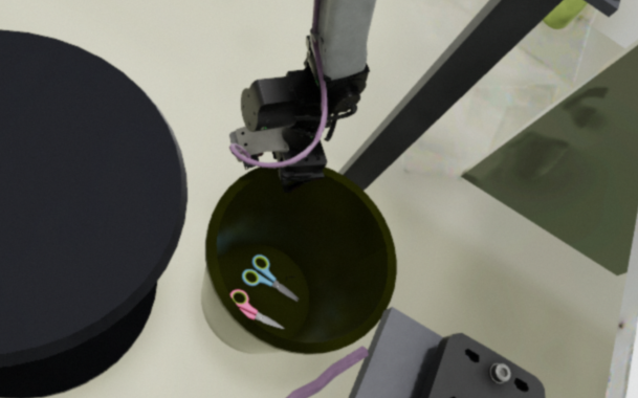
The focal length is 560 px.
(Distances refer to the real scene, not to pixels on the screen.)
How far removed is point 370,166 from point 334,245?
0.180 m

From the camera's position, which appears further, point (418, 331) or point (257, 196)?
point (257, 196)

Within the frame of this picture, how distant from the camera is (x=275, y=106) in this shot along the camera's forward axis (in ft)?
2.316

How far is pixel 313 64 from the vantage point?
69.8 centimetres

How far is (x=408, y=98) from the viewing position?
0.940 meters

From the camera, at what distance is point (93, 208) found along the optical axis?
2.025 ft

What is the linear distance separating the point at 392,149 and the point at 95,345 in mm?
618

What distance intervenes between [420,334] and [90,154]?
44.9 cm

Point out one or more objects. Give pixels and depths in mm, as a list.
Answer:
- scissors (264, 321): 1073 mm
- dark green bin (352, 236): 971 mm

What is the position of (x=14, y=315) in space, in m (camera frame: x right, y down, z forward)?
(-0.302, 0.116, 0.552)

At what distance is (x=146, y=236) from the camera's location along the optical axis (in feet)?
2.059

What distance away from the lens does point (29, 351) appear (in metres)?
0.549

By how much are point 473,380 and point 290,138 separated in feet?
1.742

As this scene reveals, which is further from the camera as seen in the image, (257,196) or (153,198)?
(257,196)

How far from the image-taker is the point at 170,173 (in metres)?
0.666

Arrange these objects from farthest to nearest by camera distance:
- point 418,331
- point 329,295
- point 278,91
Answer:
point 329,295, point 278,91, point 418,331

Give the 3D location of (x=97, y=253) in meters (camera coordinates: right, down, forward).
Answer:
(-0.238, 0.059, 0.601)

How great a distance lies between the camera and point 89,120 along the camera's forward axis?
0.655 m
